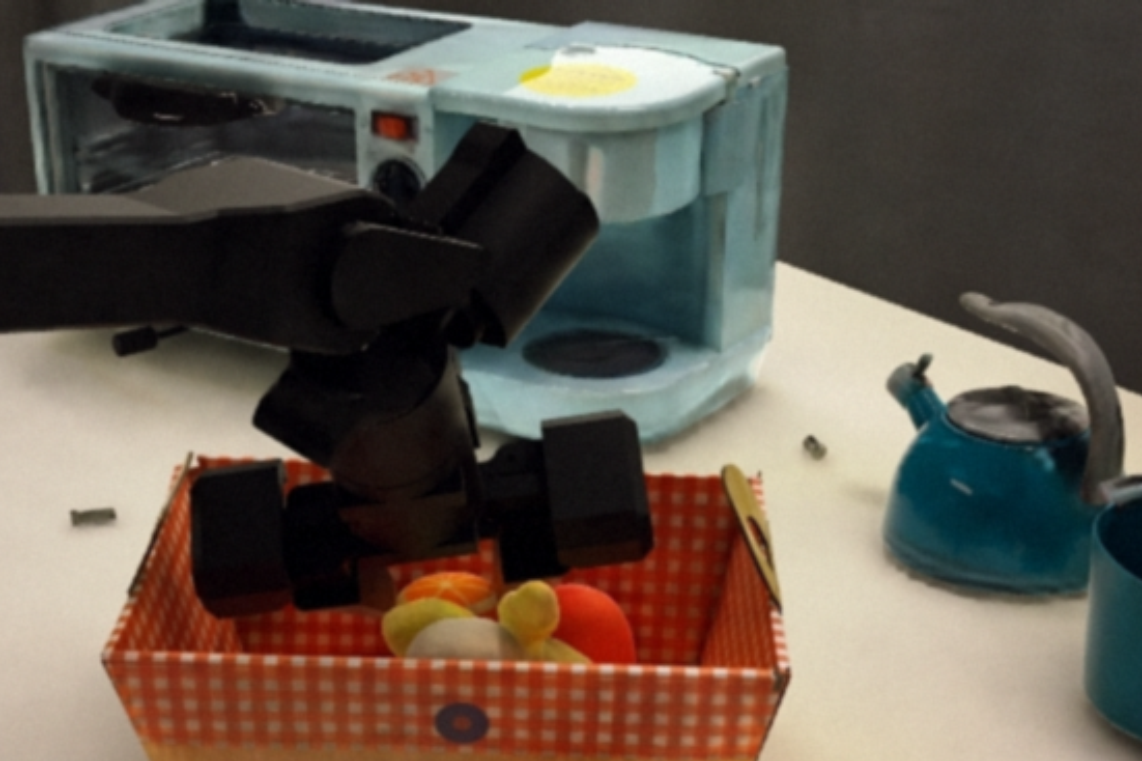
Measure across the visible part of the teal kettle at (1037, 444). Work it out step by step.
Actual size ≈ 10.7 cm
Opposite edges: (912, 441), (1125, 447)
Size in pixels = √((1125 − 912)² + (447 − 441)²) = 213 px
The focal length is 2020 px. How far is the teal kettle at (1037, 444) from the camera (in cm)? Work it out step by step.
Depth = focal length × actual size / size in pixels = 2020 × 10.7 / 213 = 101.5 cm
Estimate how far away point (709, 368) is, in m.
1.19
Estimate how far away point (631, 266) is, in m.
1.24
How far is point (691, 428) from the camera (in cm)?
120.9
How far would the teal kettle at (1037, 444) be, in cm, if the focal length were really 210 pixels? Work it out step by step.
Depth = focal length × actual size / size in pixels = 210 × 10.7 / 213 = 10.5 cm
